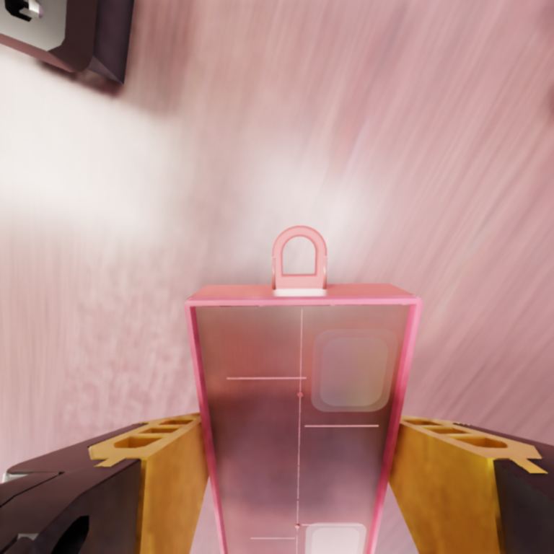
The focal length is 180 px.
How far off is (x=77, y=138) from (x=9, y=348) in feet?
0.551

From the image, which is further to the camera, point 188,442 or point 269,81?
point 269,81

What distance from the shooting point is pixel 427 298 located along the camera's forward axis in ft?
0.403

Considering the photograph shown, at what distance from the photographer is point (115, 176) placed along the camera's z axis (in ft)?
0.353

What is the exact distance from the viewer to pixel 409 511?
6.4 centimetres

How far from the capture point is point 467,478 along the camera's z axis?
43 millimetres

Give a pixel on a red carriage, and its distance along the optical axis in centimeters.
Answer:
(312, 363), 6.1 centimeters

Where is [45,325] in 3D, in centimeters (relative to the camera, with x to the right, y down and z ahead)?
(-17.2, 3.6, 13.4)

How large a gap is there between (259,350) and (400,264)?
109 mm

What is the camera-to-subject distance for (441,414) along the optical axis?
0.147 metres

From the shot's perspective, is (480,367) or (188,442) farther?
(480,367)

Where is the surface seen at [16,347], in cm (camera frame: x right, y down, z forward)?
(-20.2, 5.4, 13.9)

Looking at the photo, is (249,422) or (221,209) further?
(221,209)

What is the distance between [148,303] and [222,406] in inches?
3.87

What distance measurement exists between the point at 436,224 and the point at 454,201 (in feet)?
0.050

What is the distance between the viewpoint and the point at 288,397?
65mm

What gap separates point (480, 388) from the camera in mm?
140

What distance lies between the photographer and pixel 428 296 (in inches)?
4.82
